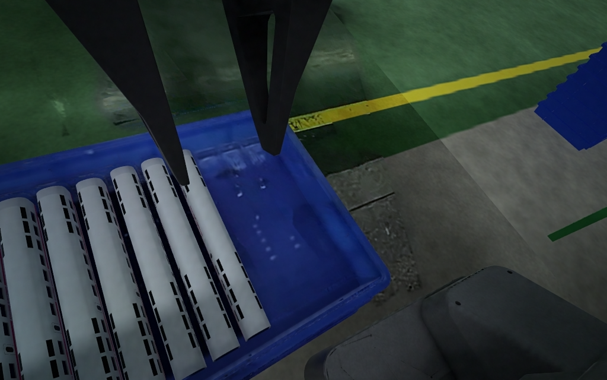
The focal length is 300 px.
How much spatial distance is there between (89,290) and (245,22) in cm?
37.0

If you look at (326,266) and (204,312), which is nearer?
(204,312)

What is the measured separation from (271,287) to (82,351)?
0.727 ft

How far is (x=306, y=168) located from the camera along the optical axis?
0.503 metres

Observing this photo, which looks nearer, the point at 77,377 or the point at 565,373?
the point at 77,377

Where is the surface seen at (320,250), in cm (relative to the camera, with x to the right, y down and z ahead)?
(2.7, 9.6, 48.3)

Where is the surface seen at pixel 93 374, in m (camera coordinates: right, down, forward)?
(-0.214, 0.188, 0.311)

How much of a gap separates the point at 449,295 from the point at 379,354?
200mm

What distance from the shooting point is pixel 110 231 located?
0.394 meters

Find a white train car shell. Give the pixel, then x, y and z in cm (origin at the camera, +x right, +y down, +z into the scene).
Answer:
(250, 325), at (-6.5, 16.4, 37.0)

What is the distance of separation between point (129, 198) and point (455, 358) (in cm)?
71.7

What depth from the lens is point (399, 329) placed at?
0.707 m

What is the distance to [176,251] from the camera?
401mm

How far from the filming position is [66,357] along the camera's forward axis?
1.101ft

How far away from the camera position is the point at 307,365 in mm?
770

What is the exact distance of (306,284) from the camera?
17.65 inches

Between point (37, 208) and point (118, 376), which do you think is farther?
point (37, 208)

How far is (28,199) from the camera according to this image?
0.425m
